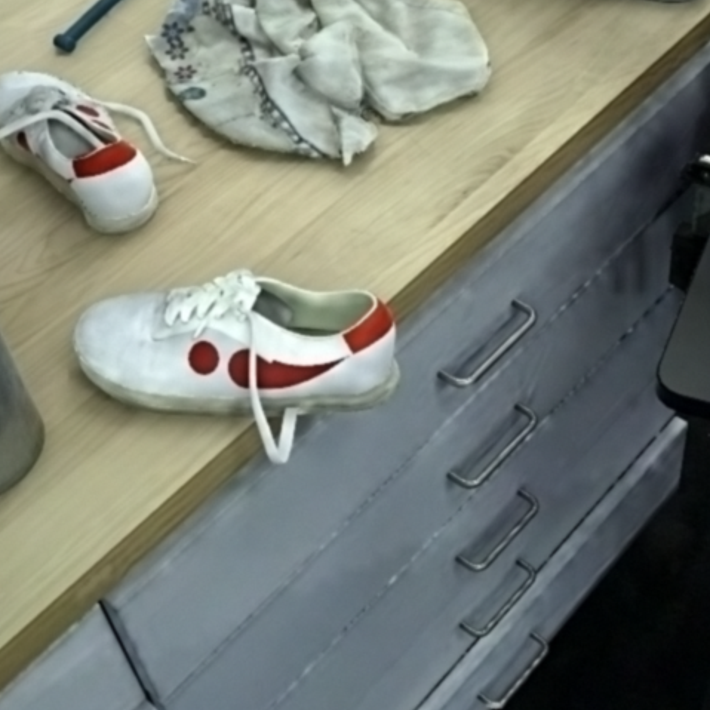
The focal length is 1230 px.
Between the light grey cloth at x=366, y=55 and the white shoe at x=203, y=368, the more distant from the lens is the light grey cloth.
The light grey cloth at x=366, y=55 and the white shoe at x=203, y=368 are 389 millimetres apart.
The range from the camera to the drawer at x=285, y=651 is 1048 millimetres.
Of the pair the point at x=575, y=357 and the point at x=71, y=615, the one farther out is the point at x=575, y=357.
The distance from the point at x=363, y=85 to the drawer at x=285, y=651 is 491 millimetres.
